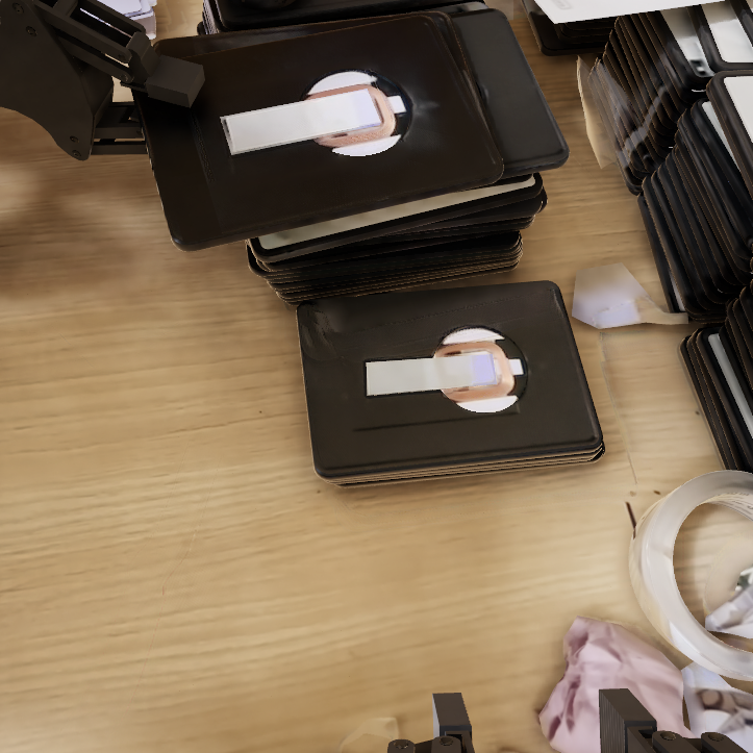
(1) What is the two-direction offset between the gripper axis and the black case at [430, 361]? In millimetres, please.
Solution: 11 to the left, 108 up
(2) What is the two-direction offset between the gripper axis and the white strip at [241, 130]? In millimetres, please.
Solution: 101 to the left, 207 up
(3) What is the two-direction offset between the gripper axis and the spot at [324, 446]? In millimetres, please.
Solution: 67 to the left, 65 up
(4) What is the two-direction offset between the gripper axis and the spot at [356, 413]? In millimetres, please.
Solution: 50 to the left, 81 up
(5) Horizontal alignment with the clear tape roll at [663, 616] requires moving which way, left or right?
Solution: right
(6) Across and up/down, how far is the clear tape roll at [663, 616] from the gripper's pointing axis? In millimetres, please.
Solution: 98 to the right, 16 down
